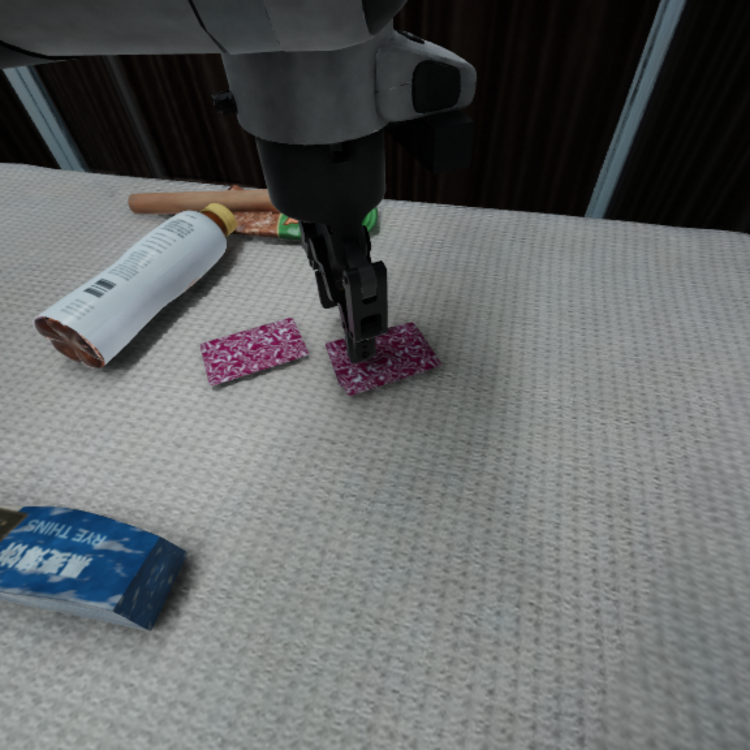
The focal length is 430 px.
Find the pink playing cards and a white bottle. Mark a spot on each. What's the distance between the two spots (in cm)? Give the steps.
Pink playing cards: at (238, 353), depth ≈ 38.7 cm
White bottle: at (112, 315), depth ≈ 36.1 cm
Offset across the image ≈ 10.0 cm
Depth offset = 38.7 - 36.1 = 2.6 cm
Distance = √(offset across the image² + depth offset²) = √(10.0² + 2.6²) = 10.3 cm
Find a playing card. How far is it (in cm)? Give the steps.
Position in the image: (399, 350)
Edges: (337, 374), (428, 344)
Span in pixels = √((428 - 337)² + (374 - 344)²) = 96 px
True span ≈ 8.6 cm
Depth = focal length · true span / span in pixels = 430 · 8.6 / 96 = 38.5 cm
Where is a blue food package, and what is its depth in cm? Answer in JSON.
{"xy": [12, 569], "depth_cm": 22.3}
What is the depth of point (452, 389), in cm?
36.6
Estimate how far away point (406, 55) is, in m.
0.215
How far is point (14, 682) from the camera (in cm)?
23.1
